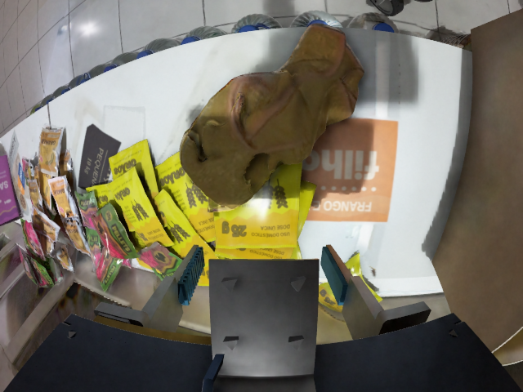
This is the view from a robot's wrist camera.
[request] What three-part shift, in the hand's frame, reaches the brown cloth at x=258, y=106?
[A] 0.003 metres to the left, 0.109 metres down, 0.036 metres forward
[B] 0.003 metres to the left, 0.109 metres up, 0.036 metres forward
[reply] [B]
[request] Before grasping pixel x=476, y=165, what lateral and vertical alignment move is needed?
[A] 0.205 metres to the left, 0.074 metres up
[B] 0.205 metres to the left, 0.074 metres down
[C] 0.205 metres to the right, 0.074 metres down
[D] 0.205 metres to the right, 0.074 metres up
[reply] [D]
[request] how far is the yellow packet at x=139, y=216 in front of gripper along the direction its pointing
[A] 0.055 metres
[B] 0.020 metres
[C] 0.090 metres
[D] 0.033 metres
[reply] [C]
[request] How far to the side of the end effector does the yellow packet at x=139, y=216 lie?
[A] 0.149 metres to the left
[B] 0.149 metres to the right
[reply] [A]
